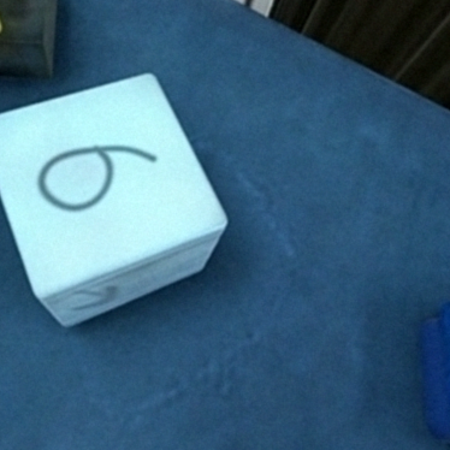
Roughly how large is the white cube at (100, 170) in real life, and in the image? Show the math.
True size ≈ 8.9 cm
Endpoints: (74, 94), (144, 294)
Size in pixels = √((144 − 74)² + (294 − 94)²) = 212 px
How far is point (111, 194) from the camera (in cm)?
16.3
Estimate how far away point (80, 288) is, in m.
0.16
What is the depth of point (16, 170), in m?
0.16
